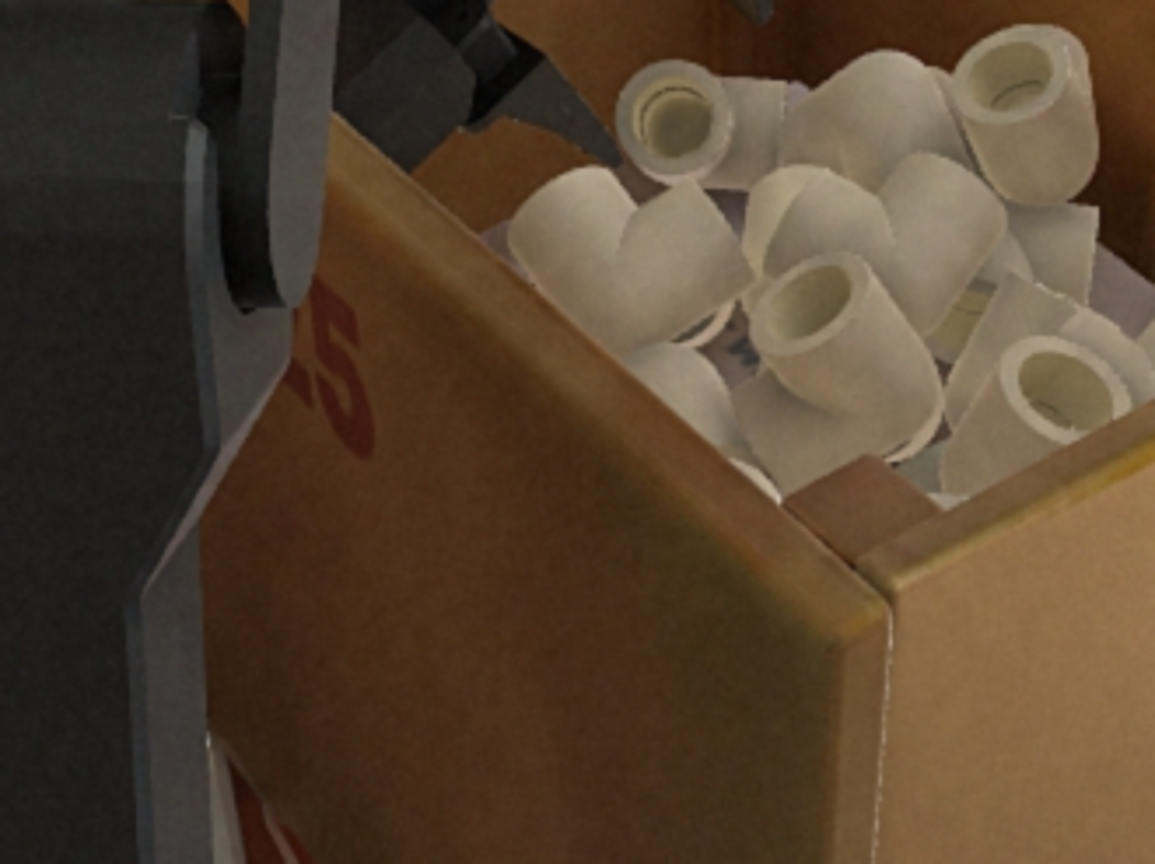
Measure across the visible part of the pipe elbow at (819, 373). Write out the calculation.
Actual size ≈ 4.7 cm
Edges: (741, 426), (903, 318)
Size in the image = √((903 - 741)² + (426 - 318)²) = 195 px
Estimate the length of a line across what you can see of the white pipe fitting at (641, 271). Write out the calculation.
Actual size ≈ 5.0 cm
Edges: (574, 169), (682, 332)
Size in the image = √((682 - 574)² + (332 - 169)²) = 196 px
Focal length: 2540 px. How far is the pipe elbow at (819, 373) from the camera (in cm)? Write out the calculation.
Distance from the camera = focal length × actual size / size in the image = 2540 × 4.7 / 195 = 61.2 cm
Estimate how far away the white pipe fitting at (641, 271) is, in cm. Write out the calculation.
Distance from the camera = focal length × actual size / size in the image = 2540 × 5.0 / 196 = 64.8 cm
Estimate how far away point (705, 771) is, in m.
0.500
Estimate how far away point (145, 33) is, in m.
0.360
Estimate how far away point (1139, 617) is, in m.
0.507
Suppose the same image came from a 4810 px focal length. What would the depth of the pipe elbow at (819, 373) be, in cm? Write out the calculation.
Distance from the camera = focal length × actual size / size in the image = 4810 × 4.7 / 195 = 115.9 cm
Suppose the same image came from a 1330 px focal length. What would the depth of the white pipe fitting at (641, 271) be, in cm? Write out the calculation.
Distance from the camera = focal length × actual size / size in the image = 1330 × 5.0 / 196 = 33.9 cm
